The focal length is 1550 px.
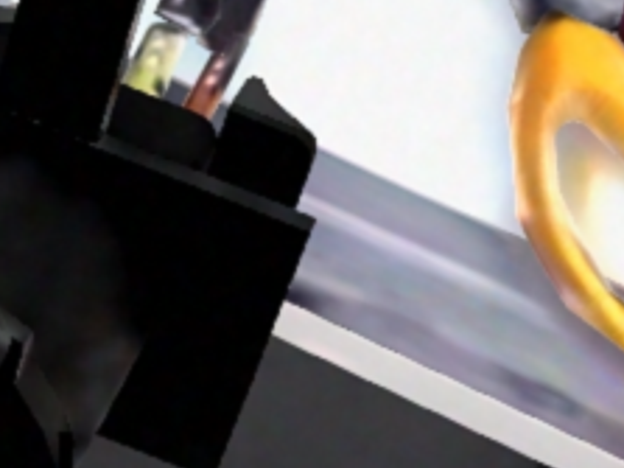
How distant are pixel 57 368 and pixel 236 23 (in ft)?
0.596

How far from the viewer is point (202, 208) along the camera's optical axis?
0.299 m

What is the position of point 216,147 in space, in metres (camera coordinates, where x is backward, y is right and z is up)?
(-0.324, -0.020, 0.018)

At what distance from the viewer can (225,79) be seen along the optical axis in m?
0.416

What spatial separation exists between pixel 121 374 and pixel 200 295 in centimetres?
2.6

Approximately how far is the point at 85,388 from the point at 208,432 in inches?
2.34

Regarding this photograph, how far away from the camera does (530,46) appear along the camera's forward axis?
42.3 cm

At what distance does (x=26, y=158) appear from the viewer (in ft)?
0.964

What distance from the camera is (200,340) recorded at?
12.34 inches

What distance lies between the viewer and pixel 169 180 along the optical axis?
0.297 metres

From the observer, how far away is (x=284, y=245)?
29.9cm

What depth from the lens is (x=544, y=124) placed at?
409mm

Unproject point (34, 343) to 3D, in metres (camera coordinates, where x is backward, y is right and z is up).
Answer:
(-0.258, -0.045, -0.018)

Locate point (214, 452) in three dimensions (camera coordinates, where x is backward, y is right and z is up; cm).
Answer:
(-32.6, -2.0, -4.5)

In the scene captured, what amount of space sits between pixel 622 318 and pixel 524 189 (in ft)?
0.138

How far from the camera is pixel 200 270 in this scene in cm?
30.5
